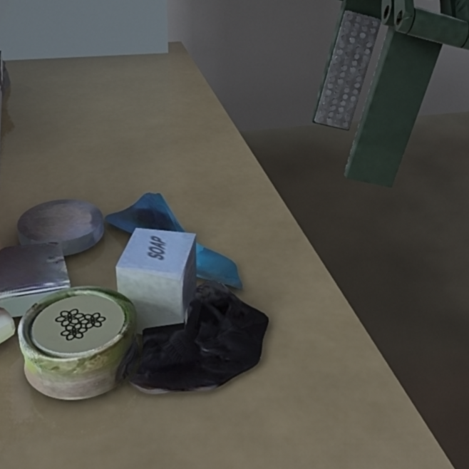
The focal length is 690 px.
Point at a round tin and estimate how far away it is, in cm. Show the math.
Pixel: (105, 373)
Edges: (27, 379), (138, 357)
Size in the image = sqrt((138 - 27)^2 + (379 - 357)^2) = 113 px
Physical size ≈ 8.1 cm
Depth = focal length * physical size / size in the image = 690 * 8.1 / 113 = 49.5 cm
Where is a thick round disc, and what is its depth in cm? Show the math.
Pixel: (80, 229)
Edges: (17, 227), (103, 227)
Size in the image = 103 - 17 = 86 px
Physical size ≈ 8.0 cm
Depth = focal length * physical size / size in the image = 690 * 8.0 / 86 = 64.2 cm
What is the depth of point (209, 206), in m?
0.754
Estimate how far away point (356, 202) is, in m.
1.786
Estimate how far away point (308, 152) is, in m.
2.023
